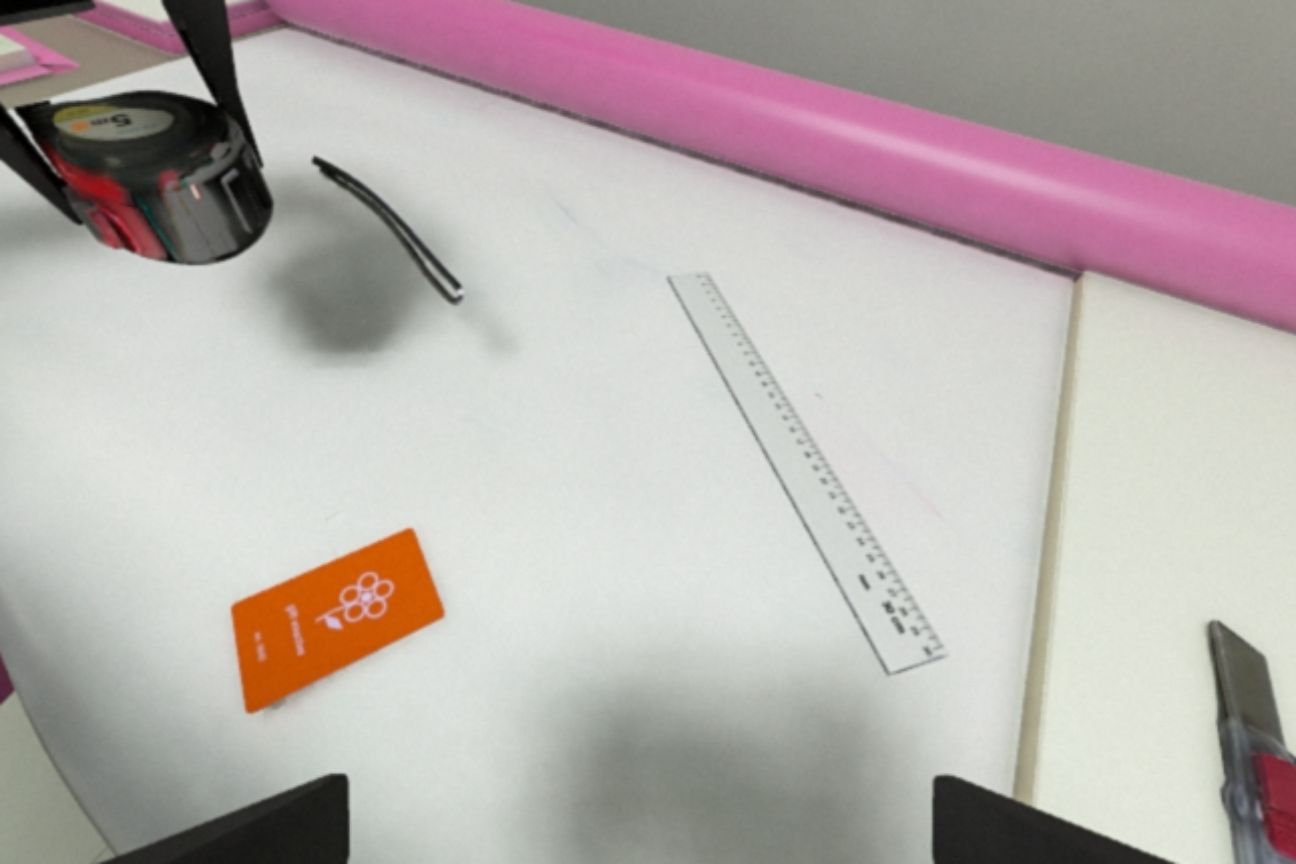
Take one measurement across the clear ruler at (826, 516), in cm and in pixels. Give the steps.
Physical span ≈ 30.5 cm
Opposite edges: (675, 275), (920, 666)
Span in pixels = √((920 − 675)² + (666 − 275)²) = 461 px
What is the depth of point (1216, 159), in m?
0.627
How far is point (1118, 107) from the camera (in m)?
0.641
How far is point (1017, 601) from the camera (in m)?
0.296
